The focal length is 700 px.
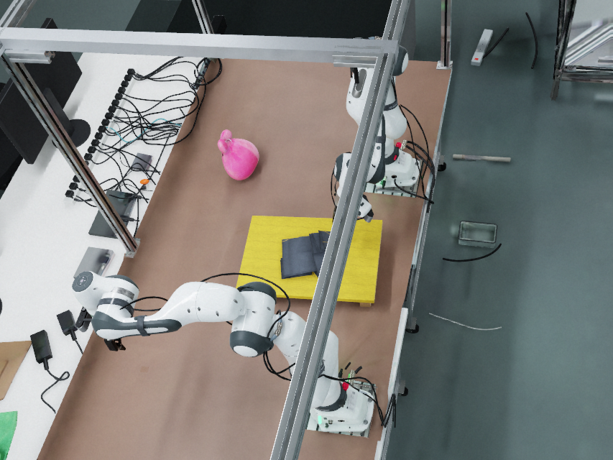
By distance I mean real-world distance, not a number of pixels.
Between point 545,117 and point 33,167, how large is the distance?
277.9cm

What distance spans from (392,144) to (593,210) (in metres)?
1.41

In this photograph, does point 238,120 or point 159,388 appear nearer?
point 159,388

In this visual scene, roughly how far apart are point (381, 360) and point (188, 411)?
72.5 centimetres

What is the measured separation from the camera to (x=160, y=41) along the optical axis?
74.74 inches

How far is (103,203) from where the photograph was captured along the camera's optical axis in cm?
266.9

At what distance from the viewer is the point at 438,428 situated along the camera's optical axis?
3.11 metres

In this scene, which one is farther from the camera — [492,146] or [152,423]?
[492,146]

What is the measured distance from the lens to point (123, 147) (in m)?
3.34

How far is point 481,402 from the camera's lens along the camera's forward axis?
3148 mm

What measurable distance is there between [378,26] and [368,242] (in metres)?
1.49

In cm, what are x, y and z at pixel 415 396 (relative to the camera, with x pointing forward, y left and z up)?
(320.6, -49.8, -75.9)

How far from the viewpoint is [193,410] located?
8.297 ft

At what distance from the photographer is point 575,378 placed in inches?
123.89

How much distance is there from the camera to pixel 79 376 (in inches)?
105.29

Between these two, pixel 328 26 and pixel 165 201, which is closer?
pixel 165 201

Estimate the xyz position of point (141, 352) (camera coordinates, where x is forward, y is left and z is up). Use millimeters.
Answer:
(2693, 637, -475)
